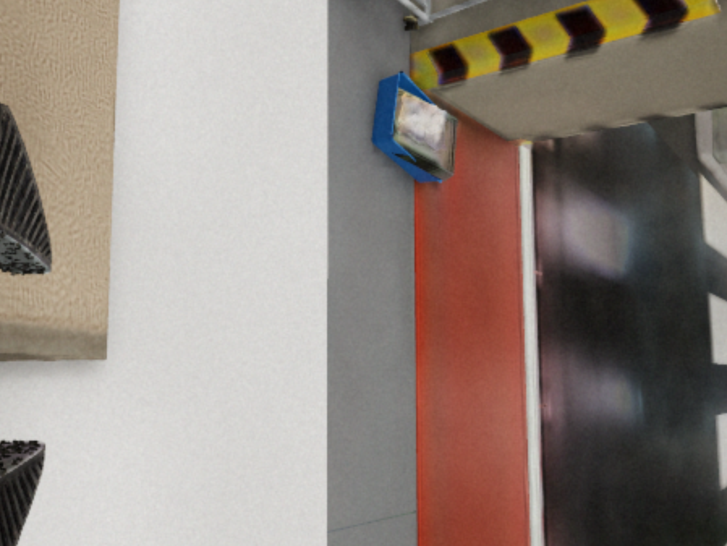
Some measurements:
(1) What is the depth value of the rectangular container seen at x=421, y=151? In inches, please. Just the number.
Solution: 80.4
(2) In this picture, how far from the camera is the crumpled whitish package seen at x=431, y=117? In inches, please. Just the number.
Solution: 80.6
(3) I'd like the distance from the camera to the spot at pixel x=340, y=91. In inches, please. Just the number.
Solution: 74.4
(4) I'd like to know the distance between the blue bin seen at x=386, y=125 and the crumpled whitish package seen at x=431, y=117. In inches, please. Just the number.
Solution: 6.0
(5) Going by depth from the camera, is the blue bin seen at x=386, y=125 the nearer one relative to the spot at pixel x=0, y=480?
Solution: no
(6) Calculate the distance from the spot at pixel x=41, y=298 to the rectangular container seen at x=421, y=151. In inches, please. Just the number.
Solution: 72.0
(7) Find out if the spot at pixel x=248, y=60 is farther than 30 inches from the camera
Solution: no
